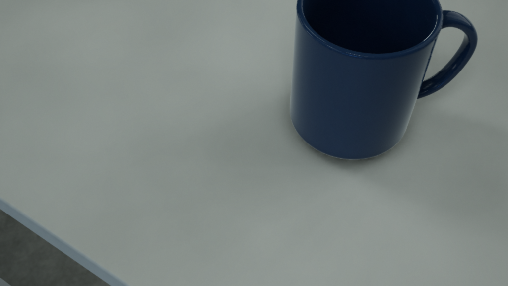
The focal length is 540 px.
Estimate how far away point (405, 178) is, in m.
0.340
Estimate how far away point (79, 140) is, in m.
0.361
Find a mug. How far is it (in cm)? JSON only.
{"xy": [358, 73], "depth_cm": 28.1}
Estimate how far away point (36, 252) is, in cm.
109.7
